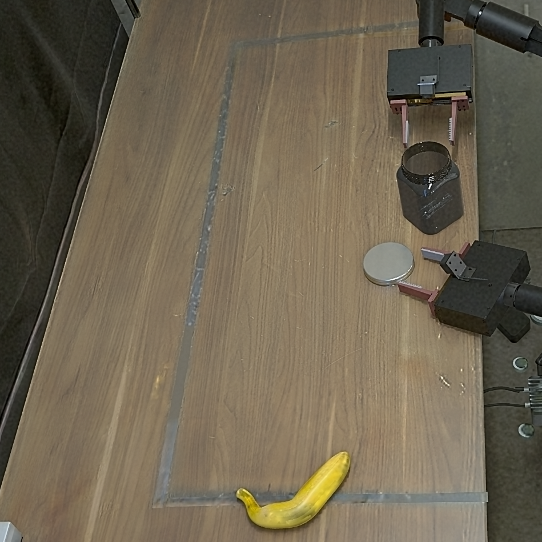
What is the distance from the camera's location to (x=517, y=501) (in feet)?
7.663

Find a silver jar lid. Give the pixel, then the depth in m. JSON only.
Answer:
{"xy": [393, 268], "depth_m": 1.684}

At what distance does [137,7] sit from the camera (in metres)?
2.405

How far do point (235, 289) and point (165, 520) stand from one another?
421 millimetres

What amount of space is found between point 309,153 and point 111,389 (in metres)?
0.574

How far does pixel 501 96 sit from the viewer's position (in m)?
2.485

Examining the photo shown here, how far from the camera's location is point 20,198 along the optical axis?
5.776 feet

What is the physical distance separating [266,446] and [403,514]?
231 millimetres

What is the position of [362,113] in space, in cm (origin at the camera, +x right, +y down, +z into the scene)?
(17.0, -29.3, 195.7)

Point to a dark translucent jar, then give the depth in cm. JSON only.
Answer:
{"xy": [434, 177], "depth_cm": 164.7}

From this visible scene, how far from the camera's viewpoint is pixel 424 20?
1793 mm

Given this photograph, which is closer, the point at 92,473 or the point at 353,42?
the point at 92,473

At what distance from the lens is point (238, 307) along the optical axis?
172.2 cm

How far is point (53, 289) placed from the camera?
1873 millimetres

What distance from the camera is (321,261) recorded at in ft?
5.729

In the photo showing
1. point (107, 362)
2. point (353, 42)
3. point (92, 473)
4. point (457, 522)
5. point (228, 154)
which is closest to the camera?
point (457, 522)

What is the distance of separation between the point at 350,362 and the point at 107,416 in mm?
389

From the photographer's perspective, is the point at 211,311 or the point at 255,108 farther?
the point at 255,108

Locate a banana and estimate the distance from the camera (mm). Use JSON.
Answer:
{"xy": [329, 473], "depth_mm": 1450}

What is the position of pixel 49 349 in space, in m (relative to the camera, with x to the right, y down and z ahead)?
(-0.371, 0.131, 1.753)
